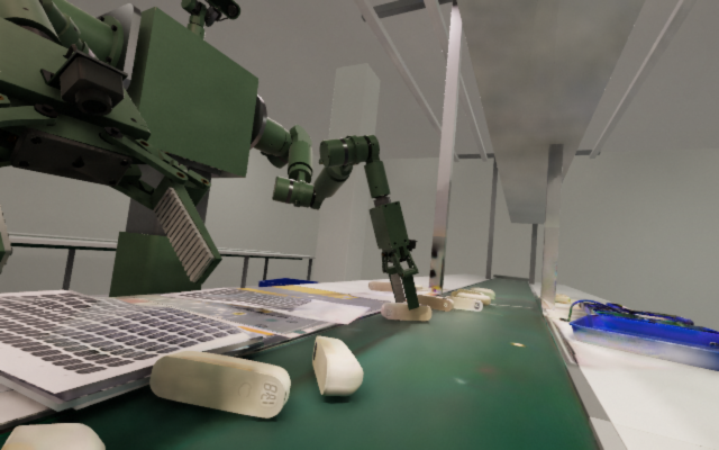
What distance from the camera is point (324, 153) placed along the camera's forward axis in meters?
0.692

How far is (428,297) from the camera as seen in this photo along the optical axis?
95.5 cm

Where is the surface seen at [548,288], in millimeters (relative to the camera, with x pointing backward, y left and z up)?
(-1206, -674, -226)

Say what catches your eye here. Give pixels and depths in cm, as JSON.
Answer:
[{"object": "blue tray", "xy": [645, 333], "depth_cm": 82.0}]

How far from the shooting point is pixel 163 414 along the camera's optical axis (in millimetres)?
253

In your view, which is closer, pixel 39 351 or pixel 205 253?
pixel 205 253

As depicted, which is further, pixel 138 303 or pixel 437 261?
pixel 437 261

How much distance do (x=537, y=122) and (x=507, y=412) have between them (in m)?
1.012

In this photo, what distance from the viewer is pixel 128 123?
23.9cm

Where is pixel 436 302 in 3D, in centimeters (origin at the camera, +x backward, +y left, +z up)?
(-93.9, -21.3, -21.3)

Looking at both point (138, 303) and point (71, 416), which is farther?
point (138, 303)

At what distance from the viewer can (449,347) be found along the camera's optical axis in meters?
0.542

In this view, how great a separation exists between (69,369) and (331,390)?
0.683 feet

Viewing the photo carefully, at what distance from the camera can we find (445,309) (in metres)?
0.920

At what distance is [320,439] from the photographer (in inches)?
9.50

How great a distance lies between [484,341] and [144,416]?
1.740 feet

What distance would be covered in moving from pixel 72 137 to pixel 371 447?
0.274 m

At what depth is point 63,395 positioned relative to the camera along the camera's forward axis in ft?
0.753
